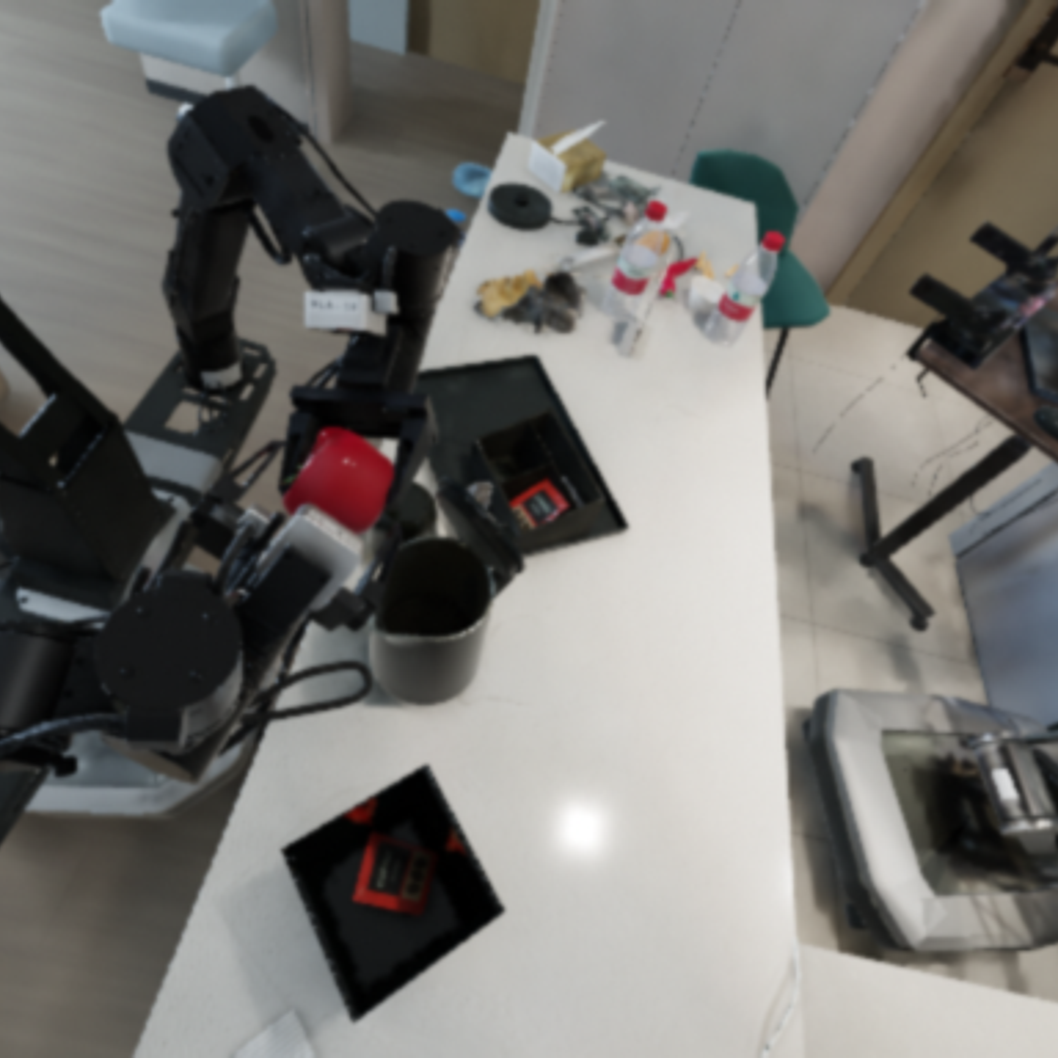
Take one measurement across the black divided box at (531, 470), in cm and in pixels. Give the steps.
Actual span ≈ 18.3 cm
Opposite edges: (508, 424), (567, 542)
Apparent span = √((567 − 508)² + (542 − 424)²) = 132 px
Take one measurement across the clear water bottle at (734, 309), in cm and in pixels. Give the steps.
Actual span ≈ 17.7 cm
Opposite edges: (715, 344), (767, 250)
Apparent span = √((767 − 715)² + (344 − 250)²) = 107 px
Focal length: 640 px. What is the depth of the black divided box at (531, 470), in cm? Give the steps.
Distance from the camera = focal length × actual span / apparent span = 640 × 18.3 / 132 = 88.7 cm
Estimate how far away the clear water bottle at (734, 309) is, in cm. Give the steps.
Distance from the camera = focal length × actual span / apparent span = 640 × 17.7 / 107 = 105.9 cm
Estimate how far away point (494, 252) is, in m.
1.215
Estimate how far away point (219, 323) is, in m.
0.889
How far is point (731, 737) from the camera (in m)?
0.781
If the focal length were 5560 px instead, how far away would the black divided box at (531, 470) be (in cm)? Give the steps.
Distance from the camera = focal length × actual span / apparent span = 5560 × 18.3 / 132 = 770.8 cm
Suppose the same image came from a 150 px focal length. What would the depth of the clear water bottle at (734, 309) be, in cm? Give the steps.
Distance from the camera = focal length × actual span / apparent span = 150 × 17.7 / 107 = 24.8 cm
